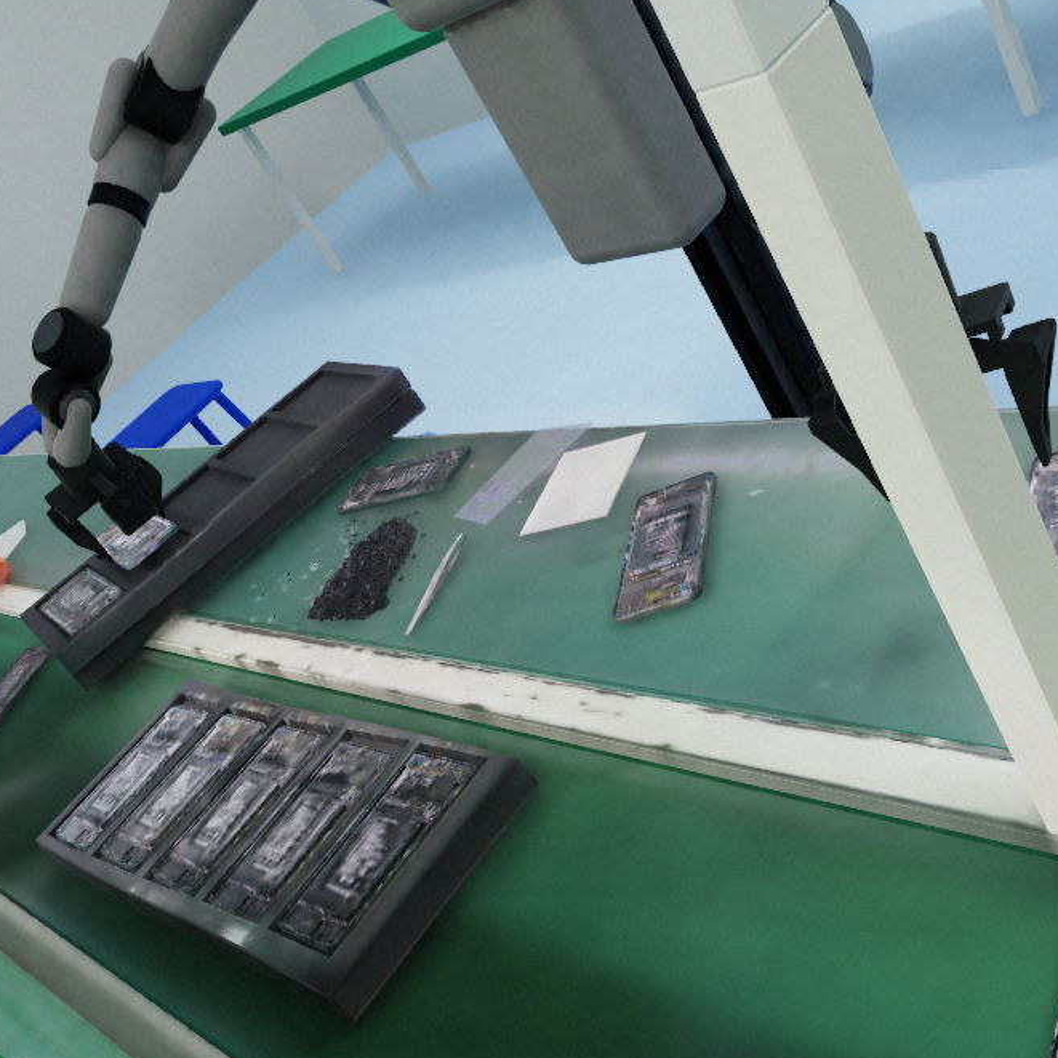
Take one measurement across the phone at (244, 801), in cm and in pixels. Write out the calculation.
True size ≈ 16.6 cm
Opposite edges: (169, 886), (307, 731)
Size in the image = √((307 - 169)² + (886 - 731)²) = 208 px
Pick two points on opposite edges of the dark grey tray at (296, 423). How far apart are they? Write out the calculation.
True size ≈ 51.0 cm
Opposite edges: (46, 645), (382, 365)
Size in the image = √((382 - 46)² + (645 - 365)²) = 437 px
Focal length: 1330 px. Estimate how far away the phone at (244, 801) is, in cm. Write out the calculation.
Distance from the camera = focal length · true size / size in the image = 1330 · 16.6 / 208 = 106.1 cm
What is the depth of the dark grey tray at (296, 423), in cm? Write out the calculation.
Distance from the camera = focal length · true size / size in the image = 1330 · 51.0 / 437 = 155.2 cm
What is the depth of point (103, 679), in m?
1.53
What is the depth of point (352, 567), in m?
1.34
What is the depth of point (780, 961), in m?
0.72
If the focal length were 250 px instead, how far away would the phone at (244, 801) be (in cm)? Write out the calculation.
Distance from the camera = focal length · true size / size in the image = 250 · 16.6 / 208 = 20.0 cm
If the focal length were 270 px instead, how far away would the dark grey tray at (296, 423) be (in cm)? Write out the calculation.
Distance from the camera = focal length · true size / size in the image = 270 · 51.0 / 437 = 31.5 cm
